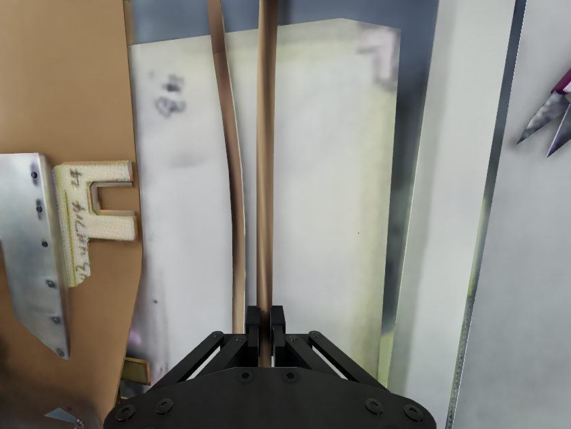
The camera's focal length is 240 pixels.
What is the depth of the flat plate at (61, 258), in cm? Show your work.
True span ≈ 15.8 cm
Edges: (58, 165), (65, 359)
Apparent span = sqrt((65 - 58)^2 + (359 - 165)^2) = 194 px
Distance from the camera = focal length * true span / apparent span = 240 * 15.8 / 194 = 19.5 cm
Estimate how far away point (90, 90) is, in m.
0.163
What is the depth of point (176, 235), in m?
0.173
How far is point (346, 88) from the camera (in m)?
0.135
